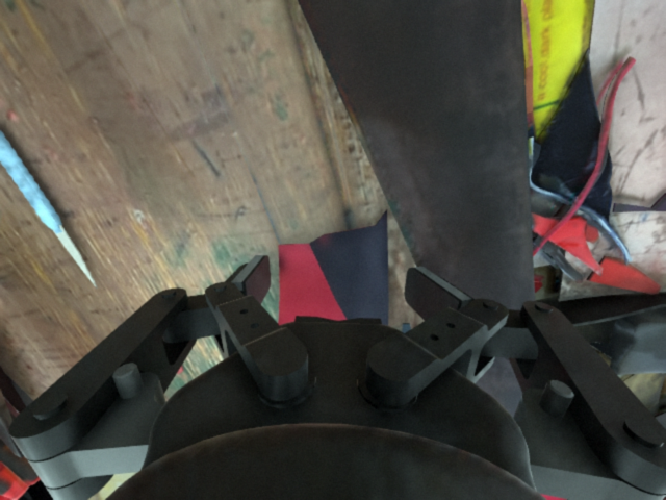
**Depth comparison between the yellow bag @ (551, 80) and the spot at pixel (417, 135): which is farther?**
Looks like the yellow bag @ (551, 80).

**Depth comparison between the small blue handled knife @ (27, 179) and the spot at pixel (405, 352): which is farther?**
Looks like the small blue handled knife @ (27, 179).

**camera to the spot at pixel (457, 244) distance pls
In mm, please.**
131 mm from the camera.

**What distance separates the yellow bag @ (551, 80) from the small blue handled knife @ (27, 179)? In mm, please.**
About 313 mm.

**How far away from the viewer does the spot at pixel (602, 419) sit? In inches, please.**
2.1 in or so.

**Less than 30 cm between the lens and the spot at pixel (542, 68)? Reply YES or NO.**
YES

